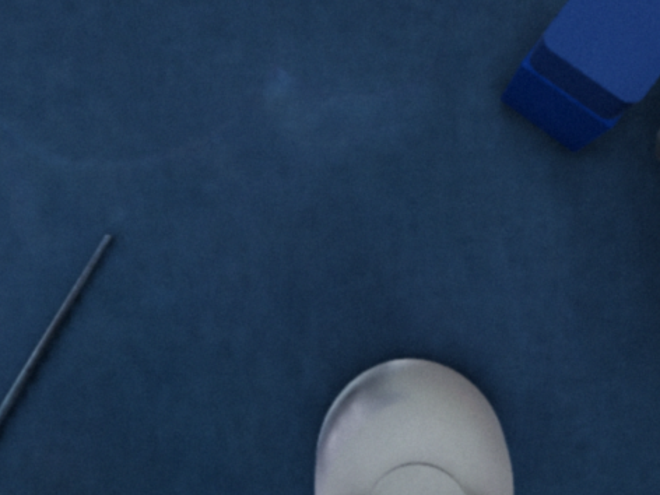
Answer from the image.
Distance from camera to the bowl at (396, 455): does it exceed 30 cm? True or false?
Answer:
False.
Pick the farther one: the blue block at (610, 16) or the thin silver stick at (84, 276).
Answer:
The thin silver stick is more distant.
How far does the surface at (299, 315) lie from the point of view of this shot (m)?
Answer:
The camera is 0.228 m from the surface at (299, 315).
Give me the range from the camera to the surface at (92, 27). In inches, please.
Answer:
The depth is 10.9 in.
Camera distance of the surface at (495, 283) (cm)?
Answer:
20.1 cm from the camera.
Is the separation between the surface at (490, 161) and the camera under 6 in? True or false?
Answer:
False.
